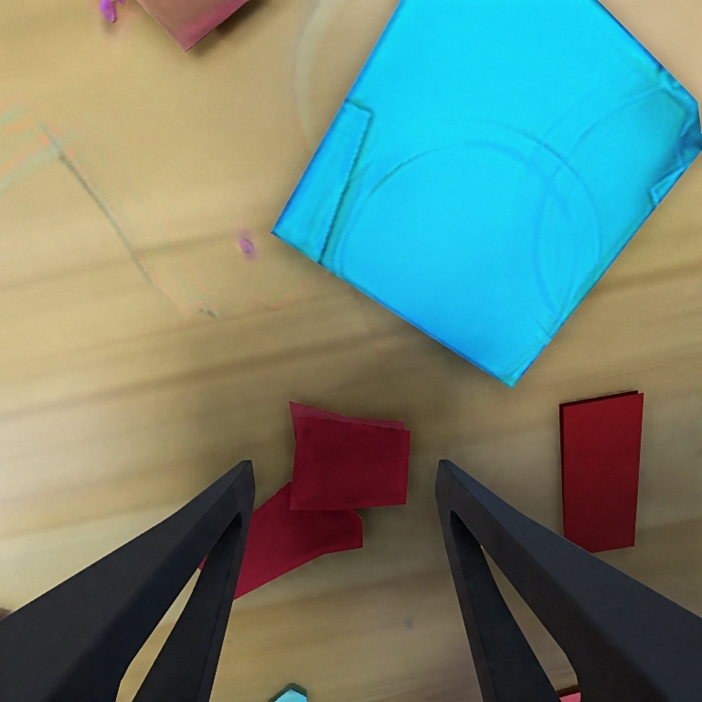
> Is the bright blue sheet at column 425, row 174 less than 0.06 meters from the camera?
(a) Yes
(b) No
b
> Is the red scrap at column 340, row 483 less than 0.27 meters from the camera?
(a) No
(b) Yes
b
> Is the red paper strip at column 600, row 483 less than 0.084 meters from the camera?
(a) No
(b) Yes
a
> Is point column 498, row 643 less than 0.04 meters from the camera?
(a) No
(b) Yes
a
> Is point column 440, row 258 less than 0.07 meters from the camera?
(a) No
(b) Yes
a
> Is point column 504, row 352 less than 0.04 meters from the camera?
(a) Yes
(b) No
b
